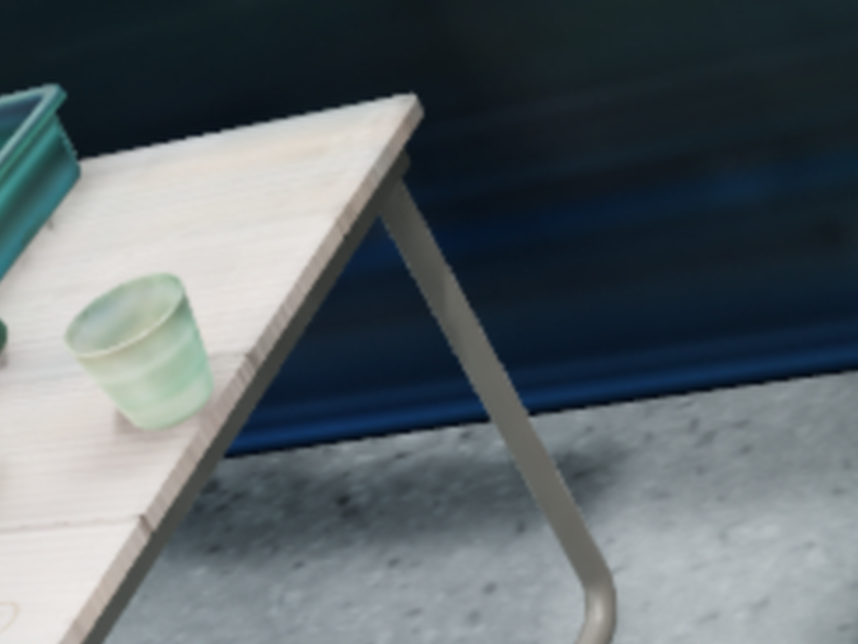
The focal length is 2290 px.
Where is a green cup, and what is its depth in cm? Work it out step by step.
Location: (145, 316)
Edge pixels: (88, 374), (202, 336)
Size in pixels = sqrt((202 - 88)**2 + (374 - 336)**2) = 120 px
True size ~ 7.0 cm
Depth = focal length * true size / size in pixels = 2290 * 7.0 / 120 = 133.6 cm
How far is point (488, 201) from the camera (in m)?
1.904
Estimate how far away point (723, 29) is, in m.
1.721
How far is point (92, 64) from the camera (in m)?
1.970
